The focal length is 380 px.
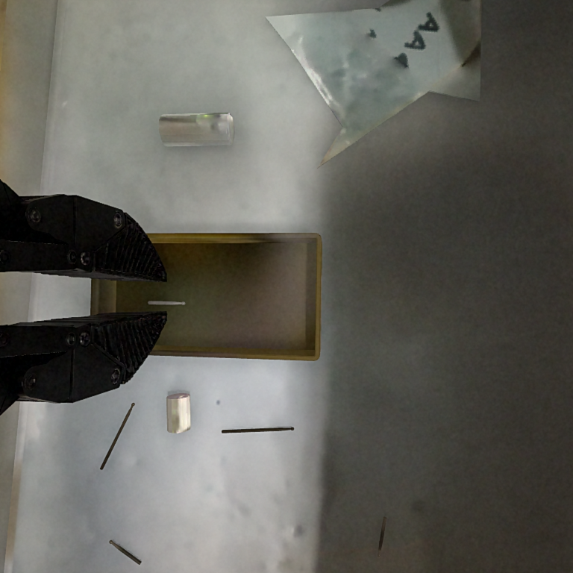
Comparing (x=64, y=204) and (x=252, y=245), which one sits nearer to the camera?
(x=64, y=204)

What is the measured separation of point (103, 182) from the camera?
0.232 metres

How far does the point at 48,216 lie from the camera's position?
0.111 metres

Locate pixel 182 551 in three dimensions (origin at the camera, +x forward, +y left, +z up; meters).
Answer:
(0.221, 0.060, -0.153)

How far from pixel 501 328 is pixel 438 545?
0.121 meters

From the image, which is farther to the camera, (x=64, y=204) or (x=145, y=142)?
(x=145, y=142)

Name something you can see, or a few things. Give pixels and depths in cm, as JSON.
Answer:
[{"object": "pale lettered wrapper", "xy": [374, 47], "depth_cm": 21.4}]

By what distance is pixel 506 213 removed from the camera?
0.206 m

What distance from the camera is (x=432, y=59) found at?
0.689 ft

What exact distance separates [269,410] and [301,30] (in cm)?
21.7

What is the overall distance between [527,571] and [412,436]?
0.293 feet

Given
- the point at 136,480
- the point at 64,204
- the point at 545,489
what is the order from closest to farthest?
the point at 64,204, the point at 545,489, the point at 136,480

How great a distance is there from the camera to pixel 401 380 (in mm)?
210

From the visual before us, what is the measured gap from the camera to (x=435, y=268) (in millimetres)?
210

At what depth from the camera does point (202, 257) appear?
21.8 centimetres

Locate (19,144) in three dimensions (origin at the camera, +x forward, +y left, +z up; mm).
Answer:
(217, 151, 81)

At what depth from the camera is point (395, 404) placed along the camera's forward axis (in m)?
0.210

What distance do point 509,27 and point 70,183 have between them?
0.266 m
